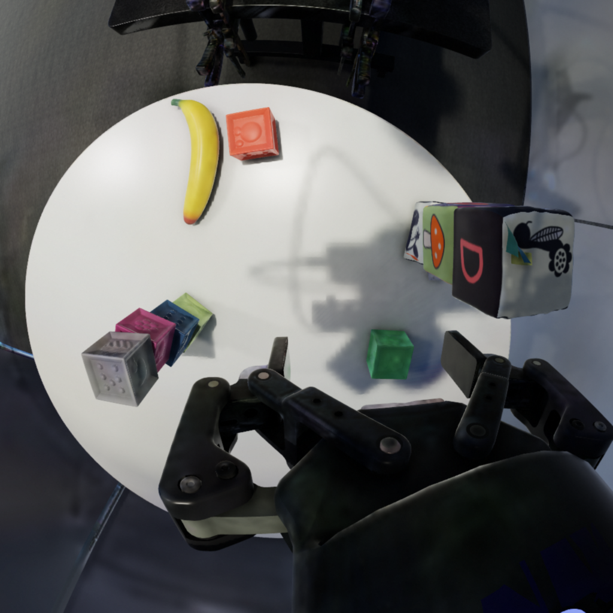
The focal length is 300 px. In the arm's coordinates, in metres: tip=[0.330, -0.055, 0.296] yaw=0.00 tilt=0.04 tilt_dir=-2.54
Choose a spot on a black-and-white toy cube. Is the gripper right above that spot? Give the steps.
Black-and-white toy cube: at (489, 267)
Spot straight below the gripper: (334, 258)
Gap right in the image ≈ 0.099 m
Gap up in the image ≈ 0.036 m (measured parallel to the ground, though from here the point appears below the landing spot)
Image right, in the arm's axes = (cos(yaw), sin(yaw)) = (cos(0.00), sin(0.00)) = (1.000, 0.000)
Image up, in the arm's axes = (-sin(yaw), cos(yaw)) = (0.000, 1.000)
Move = gap right × image right + gap up × image up = 0.099 × (1.000, 0.000) + 0.036 × (0.000, 1.000) = (0.099, 0.036) m
New position = tip + move = (0.330, -0.055) + (0.099, 0.036) = (0.429, -0.019) m
Length of the move = √(0.099² + 0.036²) = 0.105 m
Lined up (within 0.02 m)? 0.105 ≥ 0.02, so no
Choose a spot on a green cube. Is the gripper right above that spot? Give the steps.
Green cube: at (381, 364)
Spot straight below the gripper: (334, 258)
Gap right in the image ≈ 0.065 m
Gap up in the image ≈ -0.140 m
Image right, in the arm's axes = (cos(yaw), sin(yaw)) = (cos(0.00), sin(0.00)) = (1.000, 0.000)
Image up, in the arm's axes = (-sin(yaw), cos(yaw)) = (0.000, 1.000)
Move = gap right × image right + gap up × image up = 0.065 × (1.000, 0.000) + (-0.140) × (0.000, 1.000) = (0.065, -0.140) m
New position = tip + move = (0.330, -0.055) + (0.065, -0.140) = (0.395, -0.195) m
Length of the move = √(0.065² + (-0.140)²) = 0.154 m
Lined up (within 0.02 m)? 0.154 ≥ 0.02, so no
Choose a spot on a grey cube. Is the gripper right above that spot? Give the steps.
Grey cube: at (131, 377)
Spot straight below the gripper: (334, 258)
Gap right in the image ≈ -0.200 m
Gap up in the image ≈ -0.067 m
Image right, in the arm's axes = (cos(yaw), sin(yaw)) = (cos(0.00), sin(0.00)) = (1.000, 0.000)
Image up, in the arm's axes = (-sin(yaw), cos(yaw)) = (0.000, 1.000)
Move = gap right × image right + gap up × image up = -0.200 × (1.000, 0.000) + (-0.067) × (0.000, 1.000) = (-0.200, -0.067) m
New position = tip + move = (0.330, -0.055) + (-0.200, -0.067) = (0.130, -0.122) m
Length of the move = √((-0.200)² + (-0.067)²) = 0.211 m
Lined up (within 0.02 m)? 0.211 ≥ 0.02, so no
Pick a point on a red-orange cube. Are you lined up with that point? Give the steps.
Red-orange cube: at (253, 142)
Spot straight below the gripper: (334, 258)
Gap right in the image ≈ -0.097 m
Gap up in the image ≈ 0.153 m
Image right, in the arm's axes = (cos(yaw), sin(yaw)) = (cos(0.00), sin(0.00)) = (1.000, 0.000)
Image up, in the arm's axes = (-sin(yaw), cos(yaw)) = (0.000, 1.000)
Move = gap right × image right + gap up × image up = -0.097 × (1.000, 0.000) + 0.153 × (0.000, 1.000) = (-0.097, 0.153) m
New position = tip + move = (0.330, -0.055) + (-0.097, 0.153) = (0.233, 0.098) m
Length of the move = √((-0.097)² + 0.153²) = 0.181 m
Lined up (within 0.02 m)? 0.181 ≥ 0.02, so no
